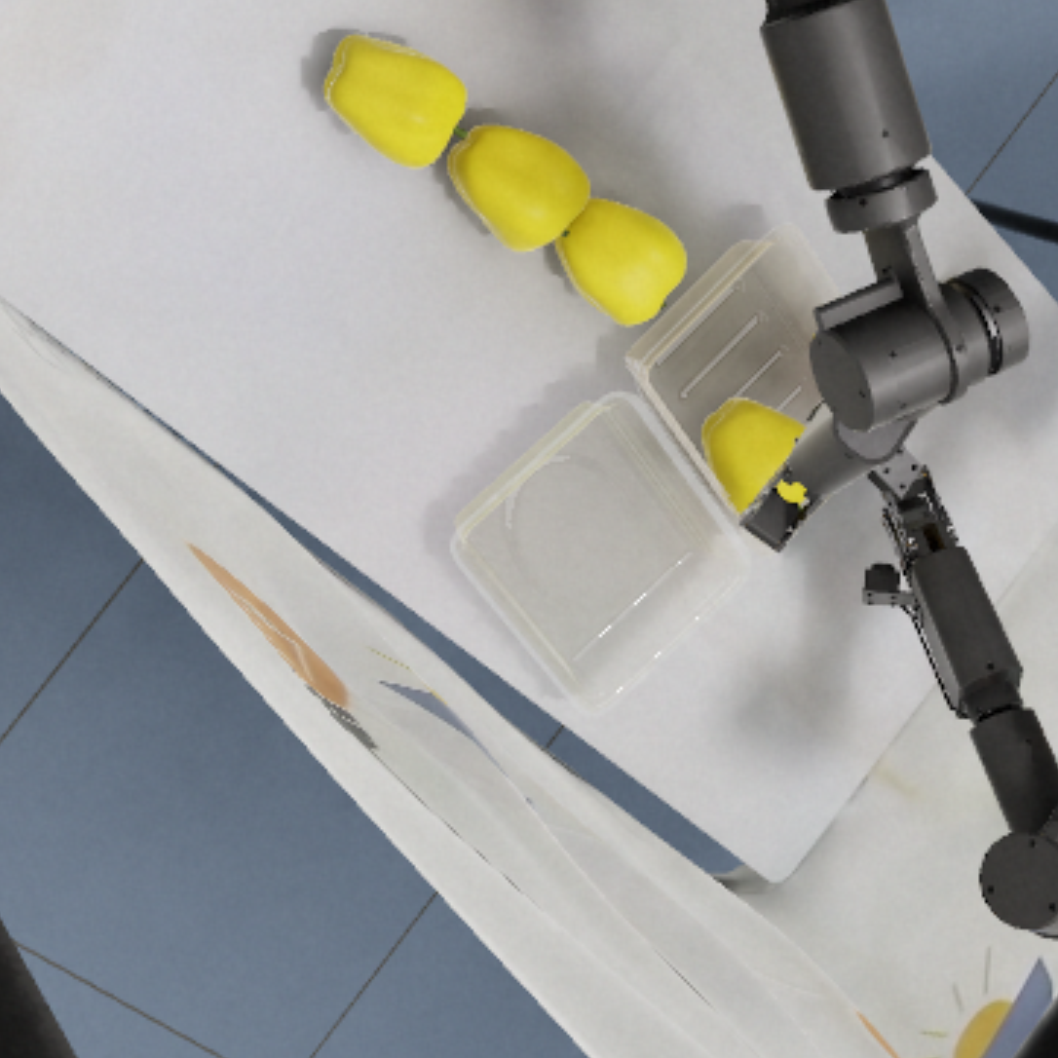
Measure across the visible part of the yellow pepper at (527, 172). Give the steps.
Physical size ≈ 6.8 cm
Edge pixels: (482, 219), (557, 143)
Size in the image = √((557 − 482)² + (219 − 143)²) = 107 px
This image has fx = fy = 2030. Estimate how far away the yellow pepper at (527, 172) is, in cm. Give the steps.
Distance = focal length × physical size ÷ size in the image = 2030 × 6.8 ÷ 107 = 129.0 cm
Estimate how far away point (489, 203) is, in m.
1.288
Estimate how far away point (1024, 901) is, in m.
1.255
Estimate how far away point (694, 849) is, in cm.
260.2
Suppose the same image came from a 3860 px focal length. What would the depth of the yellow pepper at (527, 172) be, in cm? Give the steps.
Distance = focal length × physical size ÷ size in the image = 3860 × 6.8 ÷ 107 = 245.3 cm
